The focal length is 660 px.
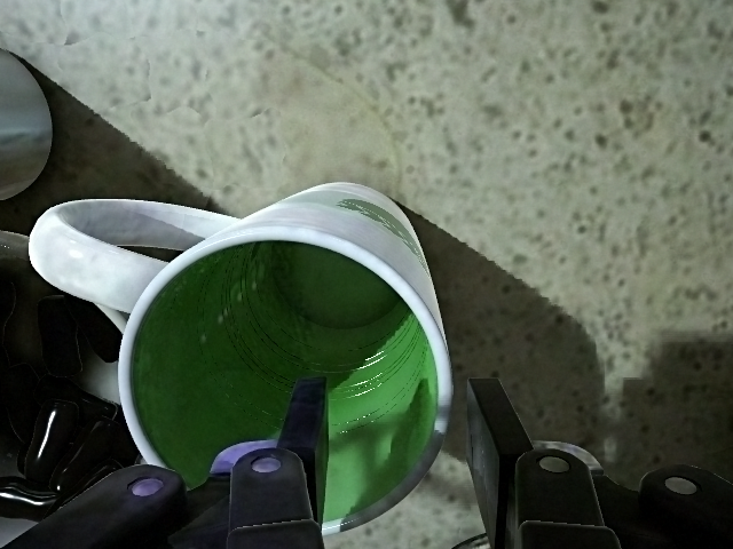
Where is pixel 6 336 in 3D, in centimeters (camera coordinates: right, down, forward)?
(-17.6, 3.1, 32.1)

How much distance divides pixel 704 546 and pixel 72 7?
11.99 inches

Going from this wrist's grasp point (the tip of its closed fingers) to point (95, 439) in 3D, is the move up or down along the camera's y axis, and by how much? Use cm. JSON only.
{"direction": "down", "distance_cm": 4.5}

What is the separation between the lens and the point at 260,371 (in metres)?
0.247

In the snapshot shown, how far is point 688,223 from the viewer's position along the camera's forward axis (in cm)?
29.5

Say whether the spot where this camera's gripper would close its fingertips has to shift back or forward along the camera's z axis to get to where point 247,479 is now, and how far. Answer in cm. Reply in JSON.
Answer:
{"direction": "back", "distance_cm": 5.2}

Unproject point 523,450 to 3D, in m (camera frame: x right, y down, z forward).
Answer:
(0.028, 0.032, 0.119)

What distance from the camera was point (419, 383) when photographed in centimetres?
20.5

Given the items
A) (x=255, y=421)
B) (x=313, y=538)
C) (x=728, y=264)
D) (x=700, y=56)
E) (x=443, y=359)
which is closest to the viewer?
(x=313, y=538)

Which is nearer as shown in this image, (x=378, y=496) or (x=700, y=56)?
(x=378, y=496)

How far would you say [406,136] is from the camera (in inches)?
11.51

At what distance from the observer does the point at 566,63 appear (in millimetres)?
281

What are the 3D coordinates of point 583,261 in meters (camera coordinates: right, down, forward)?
(0.100, -0.006, 0.302)

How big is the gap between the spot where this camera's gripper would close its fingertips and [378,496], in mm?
32

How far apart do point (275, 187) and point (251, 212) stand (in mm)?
17

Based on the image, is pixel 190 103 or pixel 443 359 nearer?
pixel 443 359

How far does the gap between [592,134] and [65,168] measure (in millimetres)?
240

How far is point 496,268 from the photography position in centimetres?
30.5

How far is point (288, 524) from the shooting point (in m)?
0.086

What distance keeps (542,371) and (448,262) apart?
7.1cm

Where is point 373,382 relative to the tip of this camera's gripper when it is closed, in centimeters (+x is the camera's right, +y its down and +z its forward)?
(-0.4, 0.8, 9.2)

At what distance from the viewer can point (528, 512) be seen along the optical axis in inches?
3.76

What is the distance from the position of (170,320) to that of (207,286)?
0.031 metres

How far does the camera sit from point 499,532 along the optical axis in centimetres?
11.9

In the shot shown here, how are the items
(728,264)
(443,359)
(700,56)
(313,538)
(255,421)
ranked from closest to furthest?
1. (313,538)
2. (443,359)
3. (255,421)
4. (700,56)
5. (728,264)

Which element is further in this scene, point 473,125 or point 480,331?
point 480,331

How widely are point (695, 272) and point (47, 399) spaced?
12.26 inches
